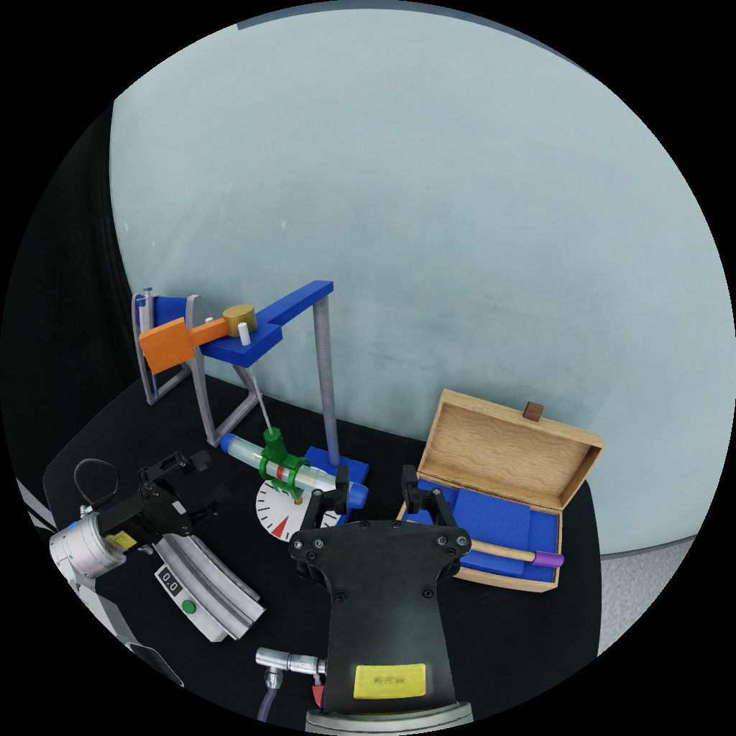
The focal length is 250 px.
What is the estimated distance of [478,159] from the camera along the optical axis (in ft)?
0.669

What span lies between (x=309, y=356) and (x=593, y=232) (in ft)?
1.591

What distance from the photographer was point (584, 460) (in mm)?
263

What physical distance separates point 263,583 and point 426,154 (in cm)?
57.9

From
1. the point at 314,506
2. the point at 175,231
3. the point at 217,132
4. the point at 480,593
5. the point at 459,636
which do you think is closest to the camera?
the point at 314,506

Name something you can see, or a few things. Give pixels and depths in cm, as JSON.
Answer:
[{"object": "clear tube", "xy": [231, 447], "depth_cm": 24.2}, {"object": "balance", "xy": [210, 599], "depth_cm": 17.2}, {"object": "rod", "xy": [543, 559], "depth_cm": 20.0}, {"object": "stand", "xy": [241, 325], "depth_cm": 12.6}]

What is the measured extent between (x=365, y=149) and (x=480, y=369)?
34.6cm

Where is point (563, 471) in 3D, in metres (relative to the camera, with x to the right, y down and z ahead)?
(0.301, 0.159, 0.286)

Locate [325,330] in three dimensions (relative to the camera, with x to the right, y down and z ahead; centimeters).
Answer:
(-4.2, -3.7, 25.3)

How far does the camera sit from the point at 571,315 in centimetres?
26.2

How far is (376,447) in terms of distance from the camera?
1.465 feet

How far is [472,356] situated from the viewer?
0.350m

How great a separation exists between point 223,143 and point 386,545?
0.548 m

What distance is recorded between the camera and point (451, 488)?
337 mm

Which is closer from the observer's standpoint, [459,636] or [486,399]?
[459,636]

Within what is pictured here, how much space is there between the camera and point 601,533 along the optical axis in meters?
0.502

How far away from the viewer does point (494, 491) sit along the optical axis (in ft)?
1.033

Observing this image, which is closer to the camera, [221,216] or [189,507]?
[189,507]
